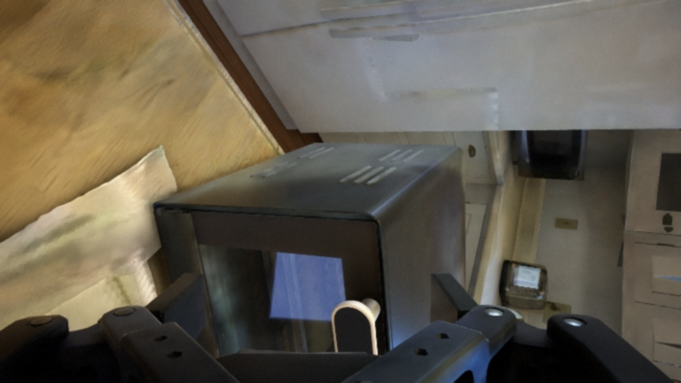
| depth of the small dark box near (527,290) | 73.7 inches |
| depth of the spot at pixel (178,140) | 14.6 inches |
| depth of the spot at pixel (293,230) | 11.2 inches |
| depth of the spot at pixel (0,7) | 10.0 inches |
| depth of the spot at pixel (20,314) | 10.2 inches |
| depth of the spot at pixel (635,107) | 48.1 inches |
| the spot at pixel (461,220) z distance from camera | 16.8 inches |
